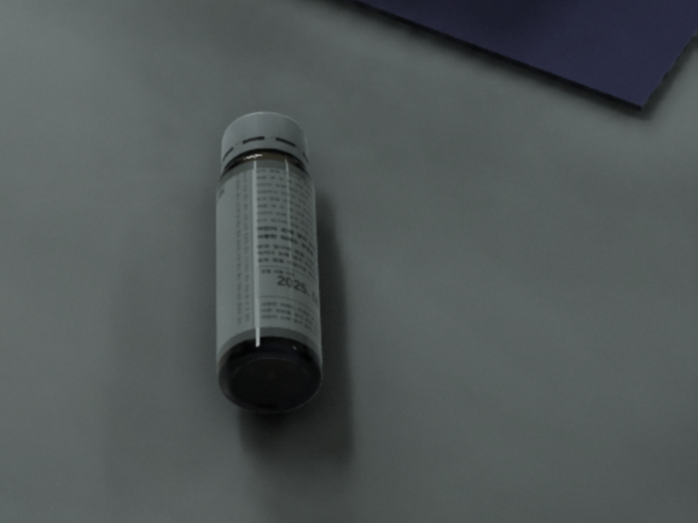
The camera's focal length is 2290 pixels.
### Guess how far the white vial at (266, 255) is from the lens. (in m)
0.526 meters.

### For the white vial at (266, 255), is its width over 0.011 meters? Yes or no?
Yes.

